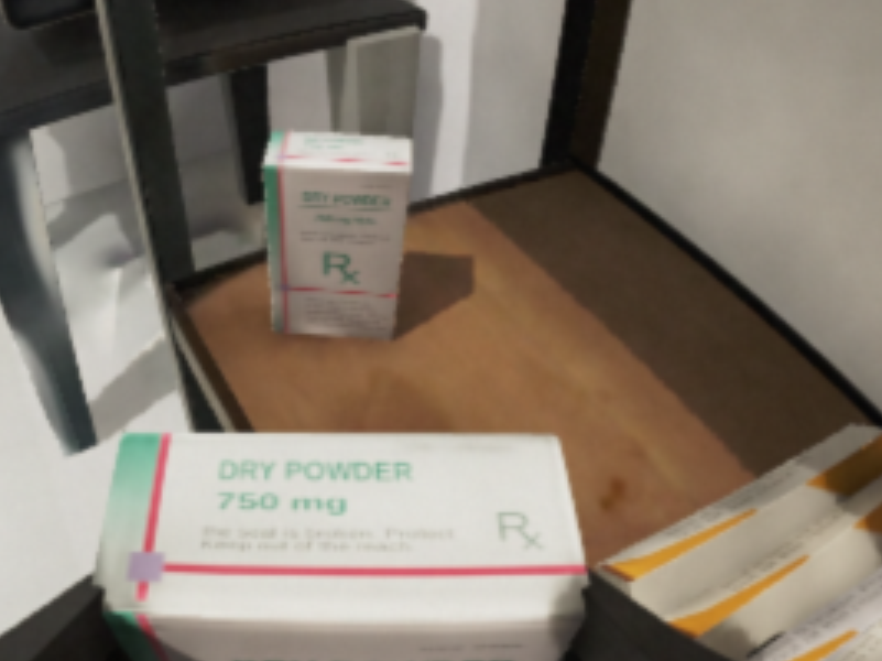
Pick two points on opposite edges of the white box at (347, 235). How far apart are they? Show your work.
True size: about 6.6 cm
Edges: (267, 230), (402, 239)
Size in the image = sqrt((402 - 267)^2 + (239 - 230)^2) = 135 px
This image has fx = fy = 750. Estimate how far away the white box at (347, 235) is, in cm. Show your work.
Depth = focal length * true size / size in the image = 750 * 6.6 / 135 = 36.7 cm
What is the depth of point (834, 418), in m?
0.373
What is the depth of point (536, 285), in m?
0.442
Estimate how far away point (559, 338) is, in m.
0.411
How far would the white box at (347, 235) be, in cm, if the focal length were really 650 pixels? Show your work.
Depth = focal length * true size / size in the image = 650 * 6.6 / 135 = 31.8 cm
